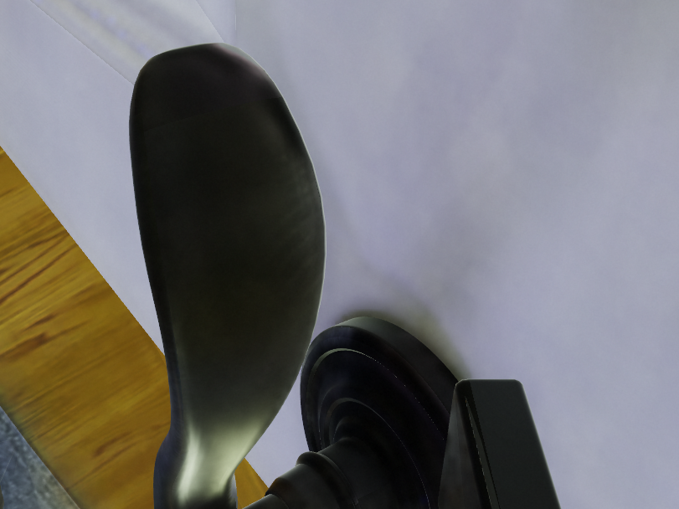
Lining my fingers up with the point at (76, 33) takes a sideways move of 6 cm to the left.
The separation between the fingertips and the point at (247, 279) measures 2 cm.
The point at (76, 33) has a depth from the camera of 29 cm.
